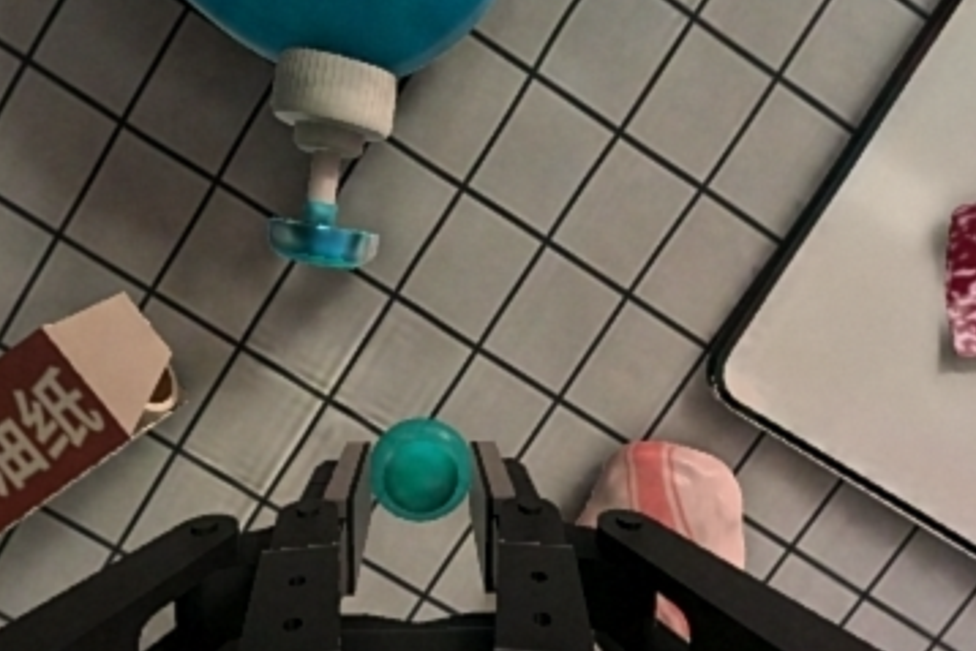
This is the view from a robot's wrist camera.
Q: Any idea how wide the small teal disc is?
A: 0.027 m
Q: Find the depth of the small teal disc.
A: 0.144 m
